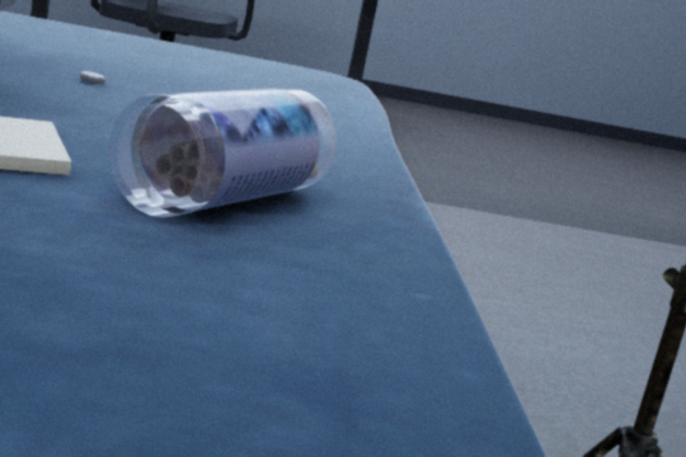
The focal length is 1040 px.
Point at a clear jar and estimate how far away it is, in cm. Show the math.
Pixel: (261, 140)
Edge pixels: (255, 88), (270, 195)
Apparent span = sqrt((270 - 255)^2 + (195 - 88)^2) = 108 px
Physical span: about 5.0 cm
Depth = focal length * physical span / apparent span = 1040 * 5.0 / 108 = 48.1 cm
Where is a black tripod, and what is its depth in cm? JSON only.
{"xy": [670, 343], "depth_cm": 117.3}
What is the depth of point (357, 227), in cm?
48.9
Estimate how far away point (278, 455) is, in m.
0.269
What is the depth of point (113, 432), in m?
0.264
